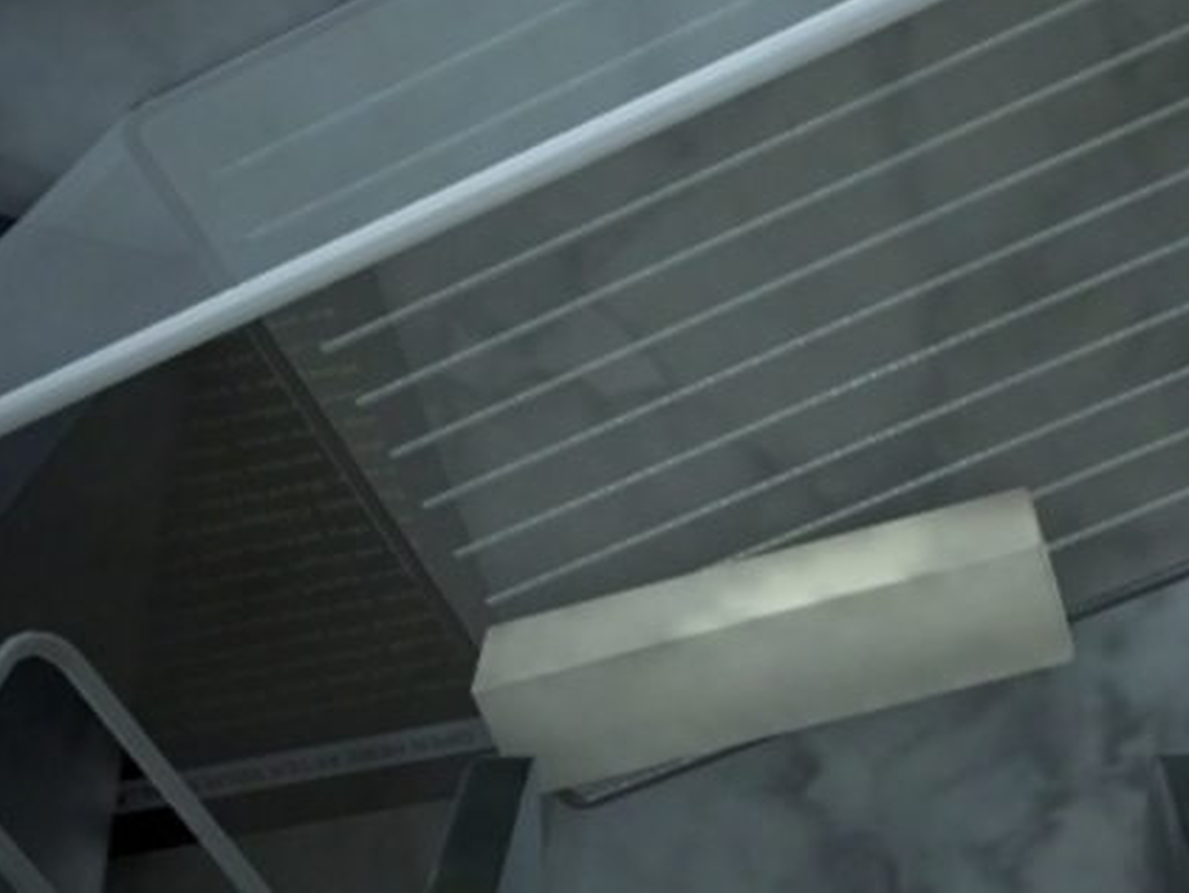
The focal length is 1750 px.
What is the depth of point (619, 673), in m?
0.28
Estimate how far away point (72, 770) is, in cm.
25.3
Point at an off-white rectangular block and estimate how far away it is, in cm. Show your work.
Location: (780, 637)
Endpoints: (485, 720), (1052, 572)
Span in pixels = sqrt((1052 - 485)^2 + (720 - 572)^2) = 586 px
Real span: about 9.4 cm
Depth = focal length * real span / span in pixels = 1750 * 9.4 / 586 = 28.1 cm
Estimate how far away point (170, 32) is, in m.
0.26
